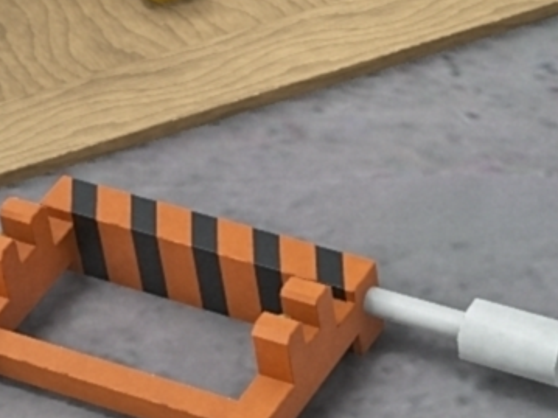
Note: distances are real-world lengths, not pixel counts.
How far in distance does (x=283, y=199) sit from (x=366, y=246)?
32 mm

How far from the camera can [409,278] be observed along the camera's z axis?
84.5 centimetres

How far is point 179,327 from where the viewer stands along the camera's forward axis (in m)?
0.834

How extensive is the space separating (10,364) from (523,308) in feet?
0.426

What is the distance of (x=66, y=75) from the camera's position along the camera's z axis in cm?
95.0

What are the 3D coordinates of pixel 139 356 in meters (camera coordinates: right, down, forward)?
(-0.035, 0.037, 0.825)

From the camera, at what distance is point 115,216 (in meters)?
0.837

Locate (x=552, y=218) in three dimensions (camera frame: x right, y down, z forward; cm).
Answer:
(7.1, 0.2, 86.2)

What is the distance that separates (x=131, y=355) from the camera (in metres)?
0.826

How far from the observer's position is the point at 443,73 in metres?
0.923

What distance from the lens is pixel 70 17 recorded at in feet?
3.202

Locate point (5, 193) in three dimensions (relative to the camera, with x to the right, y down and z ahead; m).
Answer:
(-0.074, -0.004, 0.889)

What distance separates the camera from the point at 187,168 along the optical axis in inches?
35.15

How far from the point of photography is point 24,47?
0.964 meters
